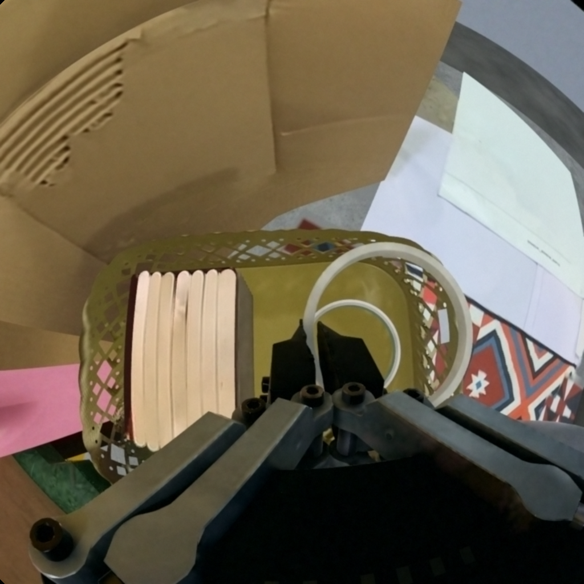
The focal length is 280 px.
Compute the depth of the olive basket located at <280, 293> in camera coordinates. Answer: ~238 mm
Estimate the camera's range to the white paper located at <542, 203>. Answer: ~470 mm
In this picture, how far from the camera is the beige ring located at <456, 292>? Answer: ~129 mm
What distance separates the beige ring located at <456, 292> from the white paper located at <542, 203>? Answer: ~661 mm
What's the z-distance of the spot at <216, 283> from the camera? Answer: ~162 mm
